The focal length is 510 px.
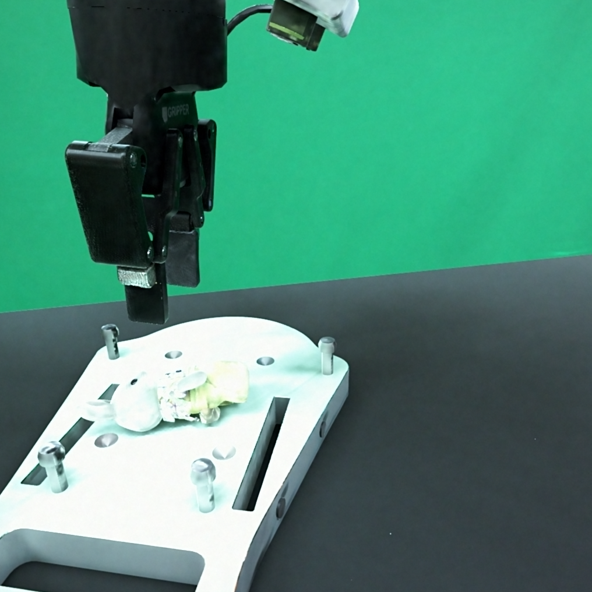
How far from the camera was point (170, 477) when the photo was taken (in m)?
0.263

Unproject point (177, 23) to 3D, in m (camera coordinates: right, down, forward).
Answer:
(-0.053, -0.121, 0.228)

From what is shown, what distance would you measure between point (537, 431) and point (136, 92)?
300mm

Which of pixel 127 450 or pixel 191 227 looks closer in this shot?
pixel 127 450

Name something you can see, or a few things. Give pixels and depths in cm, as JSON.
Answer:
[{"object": "white bunny toy", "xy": [151, 395], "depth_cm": 28.6}]

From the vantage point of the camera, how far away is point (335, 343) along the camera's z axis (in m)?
0.342

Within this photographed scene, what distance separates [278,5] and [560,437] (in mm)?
289

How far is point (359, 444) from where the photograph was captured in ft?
1.038

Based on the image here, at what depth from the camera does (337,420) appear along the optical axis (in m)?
0.339

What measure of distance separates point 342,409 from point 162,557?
0.157 metres

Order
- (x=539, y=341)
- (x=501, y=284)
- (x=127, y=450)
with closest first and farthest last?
(x=127, y=450) < (x=539, y=341) < (x=501, y=284)

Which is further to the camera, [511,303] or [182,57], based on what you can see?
[511,303]

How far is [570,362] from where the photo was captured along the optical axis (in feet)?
1.312

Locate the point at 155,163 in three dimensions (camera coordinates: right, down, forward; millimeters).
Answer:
(-69, -65, 254)

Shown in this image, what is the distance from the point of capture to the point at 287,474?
0.263 metres

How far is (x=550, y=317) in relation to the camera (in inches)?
18.66

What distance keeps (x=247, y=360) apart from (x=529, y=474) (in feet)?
0.634

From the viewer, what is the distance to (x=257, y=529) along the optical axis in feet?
0.759
